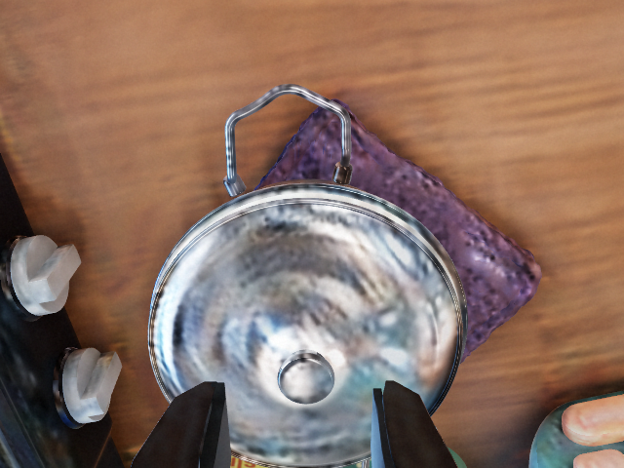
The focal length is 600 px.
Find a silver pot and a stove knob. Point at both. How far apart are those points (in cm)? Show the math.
Silver pot: at (260, 195), depth ~ 17.3 cm
Stove knob: at (50, 288), depth ~ 20.1 cm
Offset across the image ~ 7.8 cm
Depth offset = 20.1 - 17.3 = 2.8 cm
Total distance = sqrt(offset across the image**2 + depth offset**2) = sqrt(7.8**2 + 2.8**2) = 8.3 cm
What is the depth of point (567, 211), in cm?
22.4
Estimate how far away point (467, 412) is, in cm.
26.1
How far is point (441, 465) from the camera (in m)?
0.123
